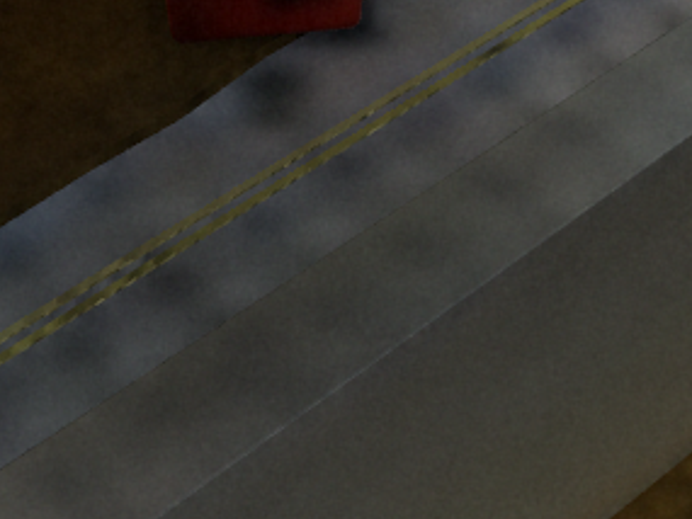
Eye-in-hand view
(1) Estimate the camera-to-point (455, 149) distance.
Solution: about 25.8 cm
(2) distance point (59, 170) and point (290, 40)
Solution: about 4.9 cm
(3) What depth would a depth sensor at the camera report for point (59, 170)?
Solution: about 25.2 cm
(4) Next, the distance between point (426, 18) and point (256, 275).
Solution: about 6.4 cm
